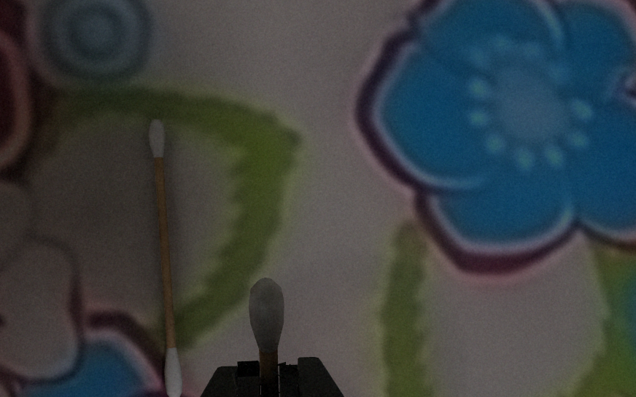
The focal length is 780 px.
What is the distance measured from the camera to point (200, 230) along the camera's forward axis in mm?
187

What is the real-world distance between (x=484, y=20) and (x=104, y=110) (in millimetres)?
96

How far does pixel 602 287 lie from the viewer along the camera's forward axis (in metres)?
0.187

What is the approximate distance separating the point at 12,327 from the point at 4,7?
7.9 cm

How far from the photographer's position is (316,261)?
0.187 meters

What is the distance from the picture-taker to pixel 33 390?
7.16 inches

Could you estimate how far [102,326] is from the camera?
184 millimetres

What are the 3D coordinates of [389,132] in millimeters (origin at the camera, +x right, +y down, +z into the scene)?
(17, -16, 191)

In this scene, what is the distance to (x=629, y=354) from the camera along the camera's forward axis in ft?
0.606

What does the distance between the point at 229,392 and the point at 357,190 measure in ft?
0.346

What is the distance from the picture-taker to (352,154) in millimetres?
190

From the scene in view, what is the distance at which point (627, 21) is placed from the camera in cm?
19.6

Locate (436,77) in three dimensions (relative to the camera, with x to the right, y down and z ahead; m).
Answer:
(0.029, -0.030, 0.193)

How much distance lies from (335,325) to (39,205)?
77mm
